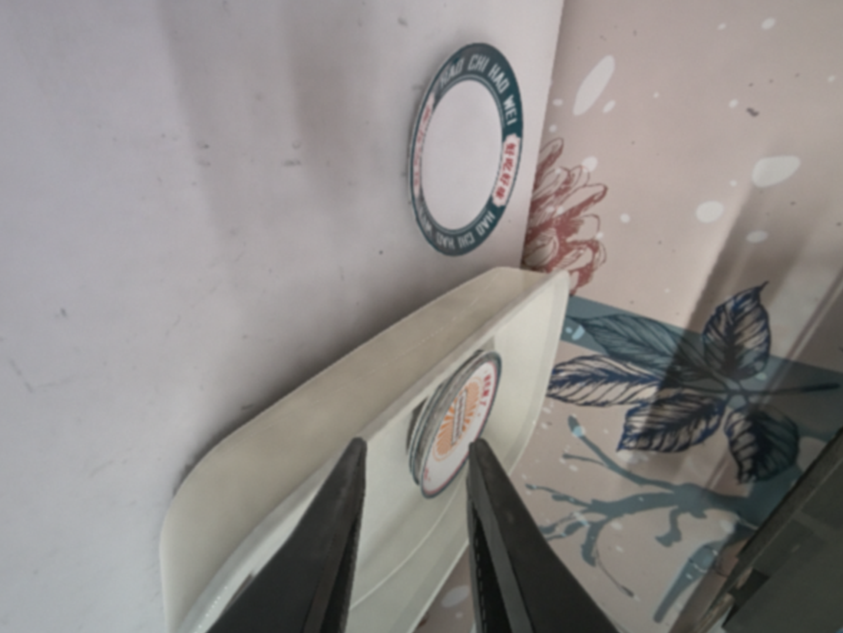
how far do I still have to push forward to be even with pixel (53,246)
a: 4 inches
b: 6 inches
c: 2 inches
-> c: 2 inches
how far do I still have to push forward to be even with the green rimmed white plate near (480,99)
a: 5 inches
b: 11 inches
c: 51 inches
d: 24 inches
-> b: 11 inches
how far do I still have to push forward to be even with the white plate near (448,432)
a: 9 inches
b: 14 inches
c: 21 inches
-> a: 9 inches
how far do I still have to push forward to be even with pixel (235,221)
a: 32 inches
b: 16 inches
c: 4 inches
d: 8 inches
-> c: 4 inches
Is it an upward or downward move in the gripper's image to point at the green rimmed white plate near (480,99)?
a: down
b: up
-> b: up
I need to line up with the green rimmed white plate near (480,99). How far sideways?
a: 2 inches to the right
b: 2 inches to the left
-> a: 2 inches to the right
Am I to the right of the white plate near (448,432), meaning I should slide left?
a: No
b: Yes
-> a: No
